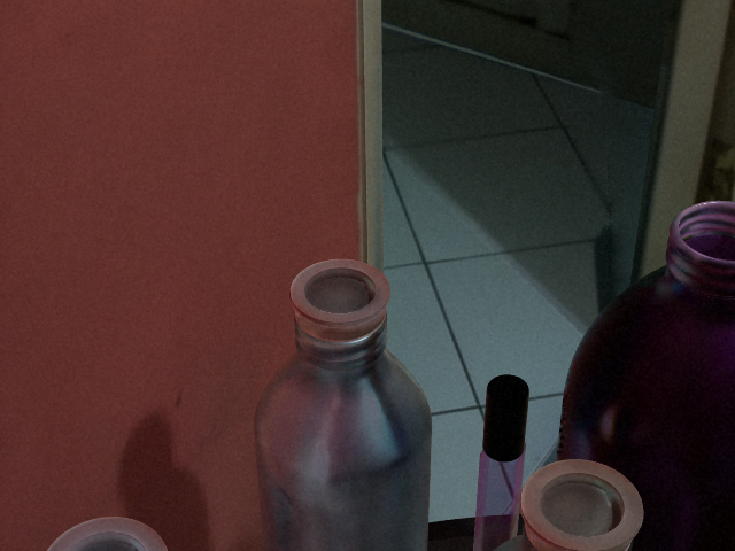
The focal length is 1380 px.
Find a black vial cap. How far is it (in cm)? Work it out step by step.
Position in the image: (504, 427)
Endpoints: (502, 461), (509, 374)
Span in pixels = sqrt((509 - 502)^2 + (461 - 374)^2) = 87 px
Physical span ≈ 3.9 cm
Distance = focal length * physical span / span in pixels = 1380 * 3.9 / 87 = 61.9 cm
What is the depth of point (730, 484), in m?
0.452
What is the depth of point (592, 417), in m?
0.469
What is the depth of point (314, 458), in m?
0.491
